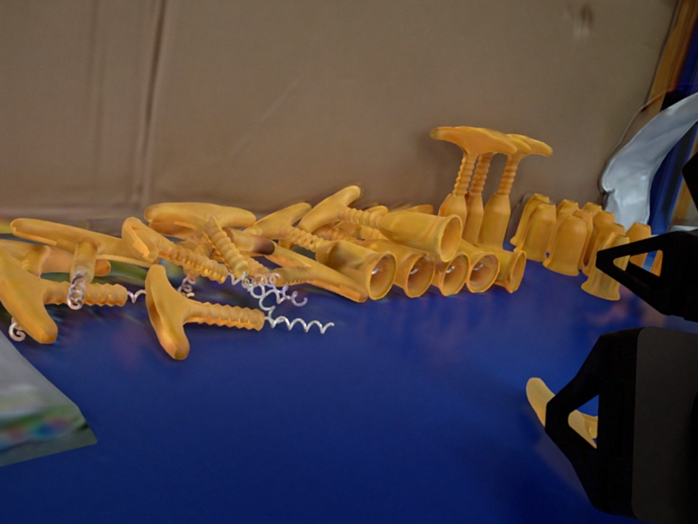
more remote of the corkscrew at (145, 242) and the point at (658, 334) ... The corkscrew at (145, 242)
more remote of the point at (584, 422) and the point at (645, 300) ... The point at (645, 300)
more remote of the point at (525, 212) and the point at (48, 416) ... The point at (525, 212)
more remote of the point at (452, 247) and the point at (651, 417) ... The point at (452, 247)
d(the point at (645, 300), the corkscrew at (145, 242)) ... 41.4 centimetres
